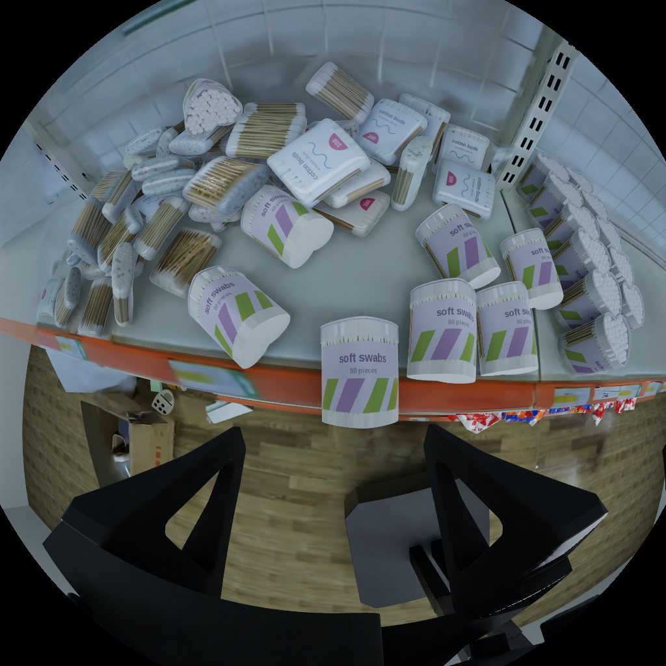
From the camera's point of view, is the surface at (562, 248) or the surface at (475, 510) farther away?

the surface at (475, 510)

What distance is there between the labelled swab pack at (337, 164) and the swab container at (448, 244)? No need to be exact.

~12 centimetres

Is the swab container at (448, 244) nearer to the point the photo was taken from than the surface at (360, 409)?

no

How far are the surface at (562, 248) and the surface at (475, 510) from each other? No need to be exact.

~107 centimetres

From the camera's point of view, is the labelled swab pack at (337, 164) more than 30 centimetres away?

no

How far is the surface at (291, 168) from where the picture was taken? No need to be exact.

~19 centimetres

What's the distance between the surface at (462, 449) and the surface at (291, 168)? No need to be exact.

~23 centimetres

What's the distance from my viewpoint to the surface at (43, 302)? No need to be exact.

~23 centimetres

